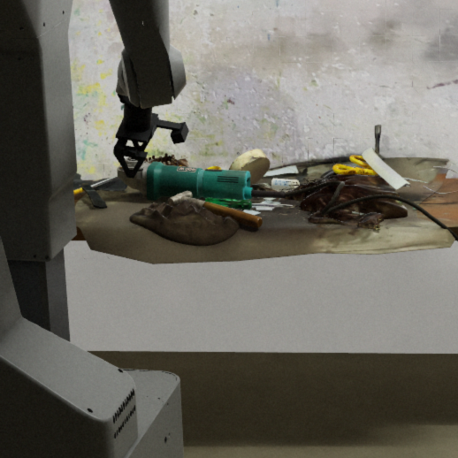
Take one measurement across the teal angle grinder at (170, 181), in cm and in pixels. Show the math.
True size ~ 12.3 cm
Opposite edges: (146, 181), (202, 181)
Size in the image = 202 - 146 = 56 px
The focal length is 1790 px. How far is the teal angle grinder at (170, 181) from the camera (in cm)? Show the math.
Distance = focal length * true size / size in the image = 1790 * 12.3 / 56 = 393.2 cm
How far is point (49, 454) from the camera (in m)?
3.119
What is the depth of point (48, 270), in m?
3.300
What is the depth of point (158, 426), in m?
3.387
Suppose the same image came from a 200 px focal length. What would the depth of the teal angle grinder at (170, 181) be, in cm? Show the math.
Distance = focal length * true size / size in the image = 200 * 12.3 / 56 = 43.9 cm
